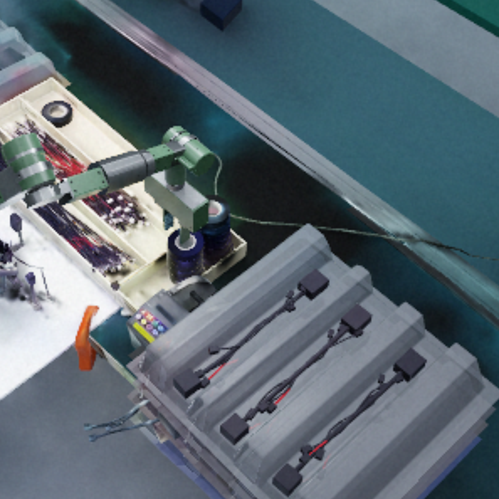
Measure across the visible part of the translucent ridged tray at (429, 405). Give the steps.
Real size ~ 49.4 cm
Edge pixels: (225, 286), (418, 479)
Apparent size = sqrt((418 - 225)**2 + (479 - 286)**2) = 273 px
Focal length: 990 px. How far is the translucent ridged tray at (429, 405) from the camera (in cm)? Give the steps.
Depth = focal length * real size / apparent size = 990 * 49.4 / 273 = 179.1 cm
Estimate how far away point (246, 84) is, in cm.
287.7
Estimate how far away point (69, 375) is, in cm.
292.4
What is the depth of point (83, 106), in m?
2.457
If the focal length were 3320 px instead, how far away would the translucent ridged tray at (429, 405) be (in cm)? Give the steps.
Depth = focal length * real size / apparent size = 3320 * 49.4 / 273 = 600.8 cm
